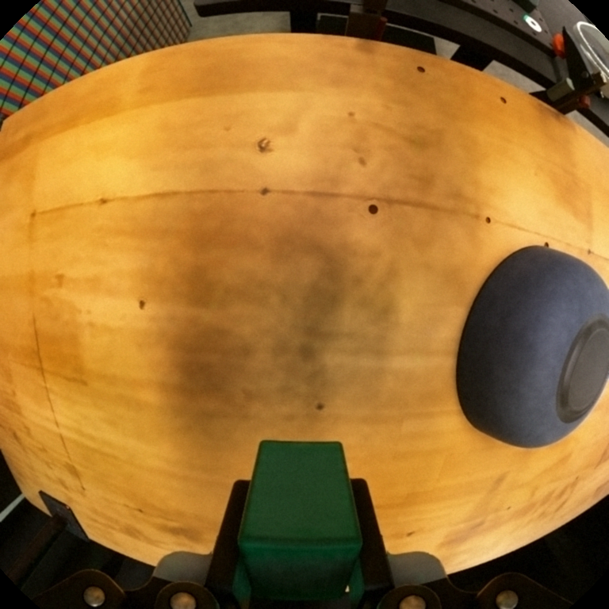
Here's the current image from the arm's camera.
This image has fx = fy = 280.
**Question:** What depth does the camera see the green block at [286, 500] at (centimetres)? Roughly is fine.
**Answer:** ~5 cm

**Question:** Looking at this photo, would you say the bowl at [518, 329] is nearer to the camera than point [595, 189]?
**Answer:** yes

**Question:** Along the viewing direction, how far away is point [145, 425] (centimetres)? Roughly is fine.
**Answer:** ~19 cm

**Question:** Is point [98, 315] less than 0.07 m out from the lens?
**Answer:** no

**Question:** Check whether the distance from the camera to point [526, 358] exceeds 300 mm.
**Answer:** no

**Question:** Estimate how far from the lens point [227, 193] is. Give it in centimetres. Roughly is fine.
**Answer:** ~16 cm

